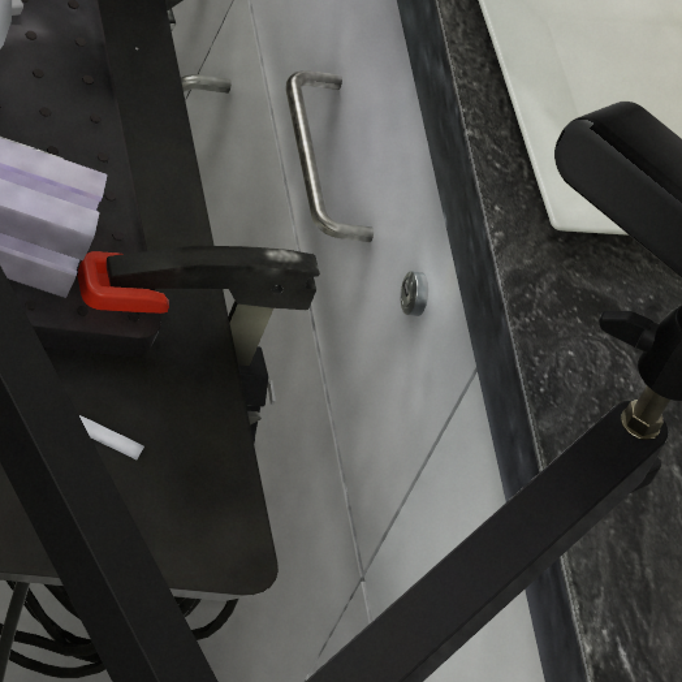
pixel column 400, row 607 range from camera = 2.15 m.
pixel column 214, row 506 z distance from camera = 2.73 m.
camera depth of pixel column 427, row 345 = 2.82 m.
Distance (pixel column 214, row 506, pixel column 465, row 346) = 0.14 m.
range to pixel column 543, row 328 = 2.71 m.
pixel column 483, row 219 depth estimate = 2.75 m.
